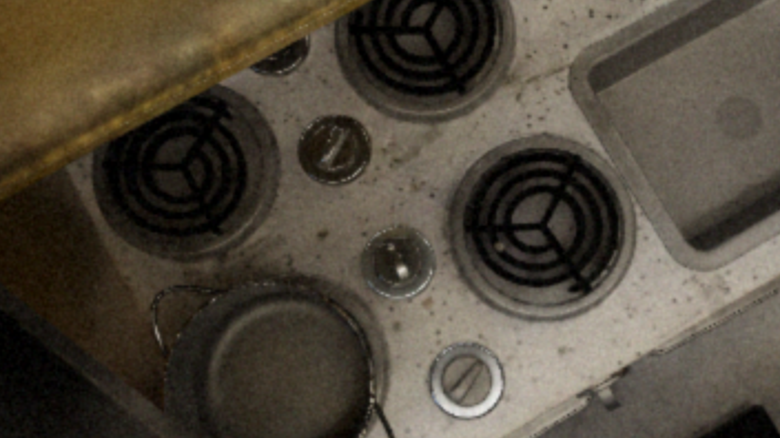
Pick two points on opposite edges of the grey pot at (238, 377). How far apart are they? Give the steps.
Actual span ≈ 13.6 cm
Edge pixels: (162, 400), (374, 372)
Span in the image = sqrt((374 - 162)^2 + (400 - 372)^2) = 214 px
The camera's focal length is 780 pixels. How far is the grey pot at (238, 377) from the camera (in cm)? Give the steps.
Distance = focal length * actual span / span in the image = 780 * 13.6 / 214 = 49.6 cm
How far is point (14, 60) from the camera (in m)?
0.33
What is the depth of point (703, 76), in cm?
64.6
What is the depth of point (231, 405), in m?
0.53
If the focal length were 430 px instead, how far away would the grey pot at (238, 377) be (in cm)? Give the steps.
Distance = focal length * actual span / span in the image = 430 * 13.6 / 214 = 27.3 cm
